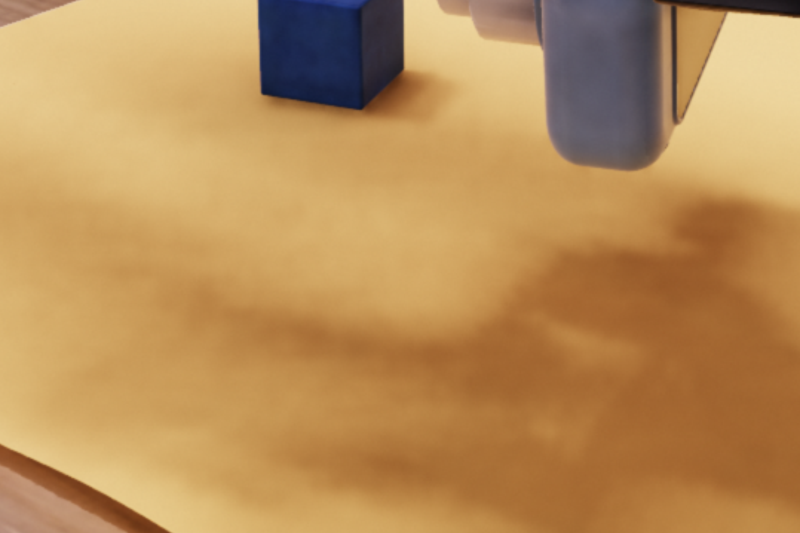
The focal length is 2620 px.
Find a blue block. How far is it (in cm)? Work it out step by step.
Position in the image: (348, 15)
Opposite edges: (258, 30), (403, 45)
Apparent size = √((403 - 258)² + (45 - 30)²) = 146 px
Actual size ≈ 3.5 cm
Distance = focal length × actual size / apparent size = 2620 × 3.5 / 146 = 62.8 cm
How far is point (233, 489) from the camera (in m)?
0.435
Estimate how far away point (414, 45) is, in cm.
61.7
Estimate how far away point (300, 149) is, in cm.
56.3
